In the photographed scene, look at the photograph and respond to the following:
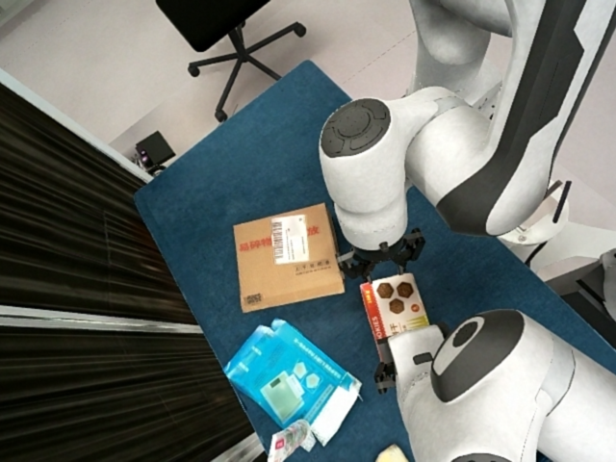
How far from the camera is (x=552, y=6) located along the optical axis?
215mm

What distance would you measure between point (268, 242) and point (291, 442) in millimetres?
352

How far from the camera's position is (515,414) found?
0.277 meters

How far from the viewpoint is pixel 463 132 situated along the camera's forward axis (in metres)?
0.330

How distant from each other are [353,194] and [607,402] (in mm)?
269

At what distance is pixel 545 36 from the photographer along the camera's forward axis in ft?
0.738

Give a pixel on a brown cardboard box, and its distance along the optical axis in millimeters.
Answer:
(274, 257), 687 millimeters

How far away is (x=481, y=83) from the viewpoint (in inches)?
26.35

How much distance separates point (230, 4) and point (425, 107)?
4.613ft

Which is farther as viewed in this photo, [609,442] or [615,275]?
[615,275]

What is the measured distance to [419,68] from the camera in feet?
2.048

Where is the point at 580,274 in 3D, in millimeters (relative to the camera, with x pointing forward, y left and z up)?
(748, -568, -92)

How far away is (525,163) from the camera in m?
0.285

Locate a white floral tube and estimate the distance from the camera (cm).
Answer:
(280,440), 51.4 cm

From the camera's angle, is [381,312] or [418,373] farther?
[381,312]

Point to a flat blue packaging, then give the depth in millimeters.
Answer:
[293,369], 683 millimeters

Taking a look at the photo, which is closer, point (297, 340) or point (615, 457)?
point (615, 457)

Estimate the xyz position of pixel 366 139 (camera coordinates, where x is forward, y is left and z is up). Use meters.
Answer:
(0.317, -0.053, 0.083)

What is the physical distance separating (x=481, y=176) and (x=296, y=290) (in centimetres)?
42.6

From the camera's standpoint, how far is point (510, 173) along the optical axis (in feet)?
0.947
